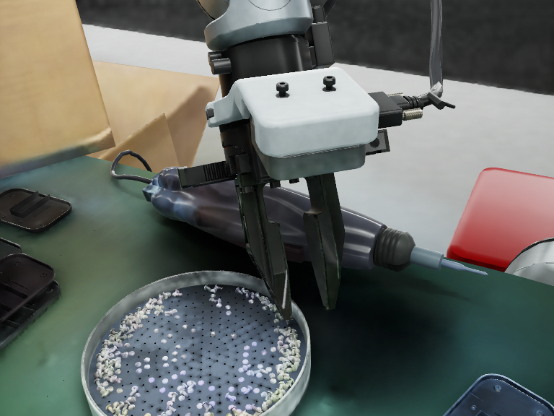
**Question:** What's the camera depth reading for the dark grey cord at pixel (135, 178)?
**Answer:** ~46.1 centimeters.

**Question:** What's the camera depth reading for the loose dark plate at pixel (40, 206)?
**Answer:** ~46.7 centimeters.

**Question:** What's the camera depth reading for the surface at (172, 76)?
**Answer:** ~109.0 centimeters.

